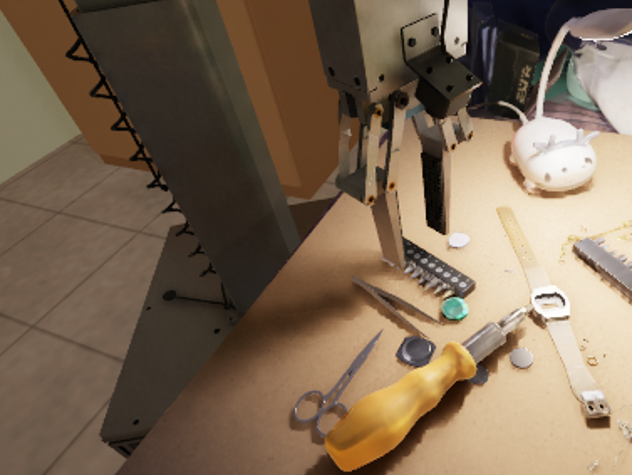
### camera to the yellow screwdriver seen at (381, 423) distance pls
Use centimetres.
~26.0 cm

### camera to the spot at pixel (228, 240) distance pls
Use centimetres.
~81.0 cm

### camera to the watch seen at (552, 316) distance pls
Use centimetres.
~31.0 cm

### camera to the white animal shaped lamp seen at (564, 161) distance pls
Use centimetres.
~39.0 cm

